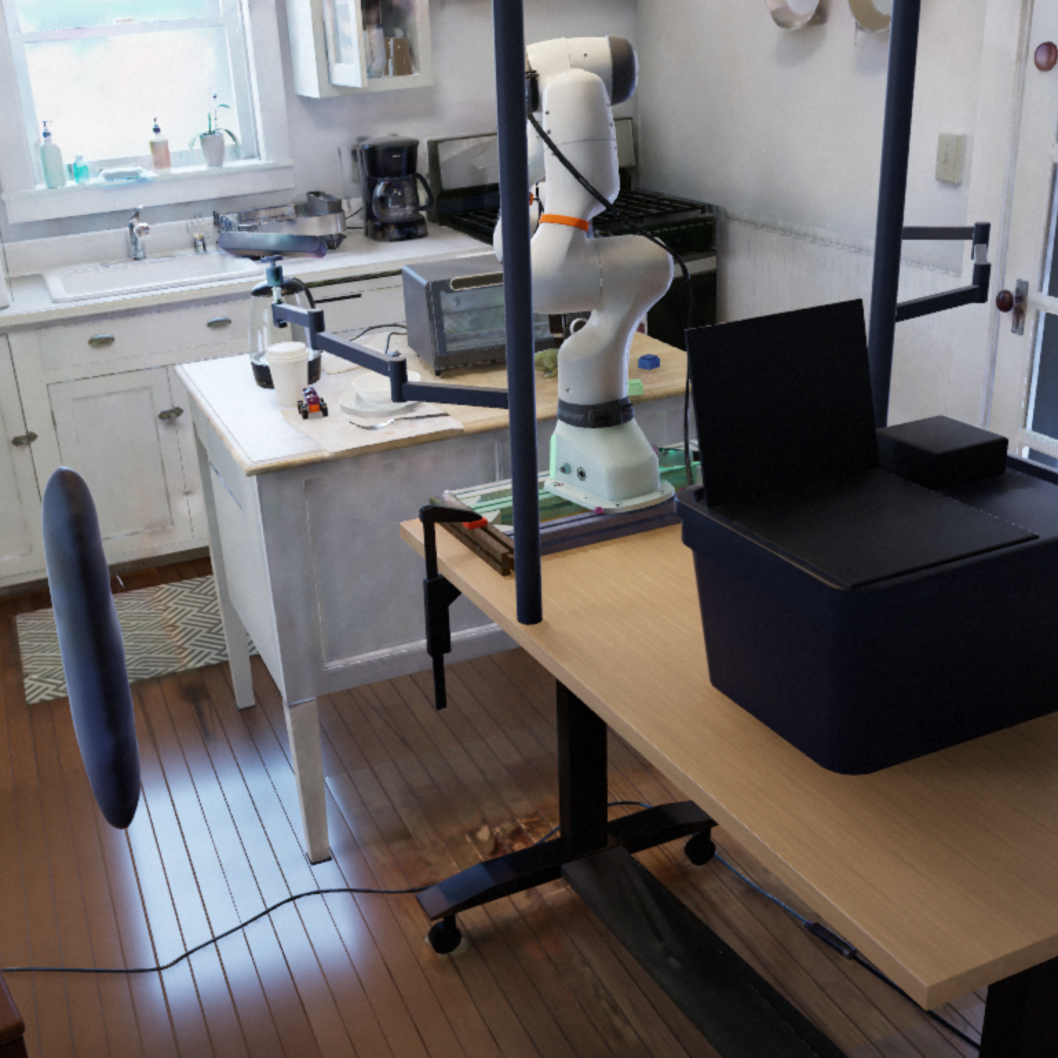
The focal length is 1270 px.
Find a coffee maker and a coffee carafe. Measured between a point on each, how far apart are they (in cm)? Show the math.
Coffee maker: at (379, 150), depth ≈ 413.9 cm
Coffee carafe: at (400, 193), depth ≈ 417.7 cm
Difference in the image plane ≈ 14.6 cm
Depth difference = 417.7 - 413.9 = 3.8 cm
Total distance = √(difference in the image plane² + depth difference²) = √(14.6² + 3.8²) = 15.1 cm
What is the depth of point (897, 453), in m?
1.50
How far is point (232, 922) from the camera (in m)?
2.51
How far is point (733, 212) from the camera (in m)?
4.21
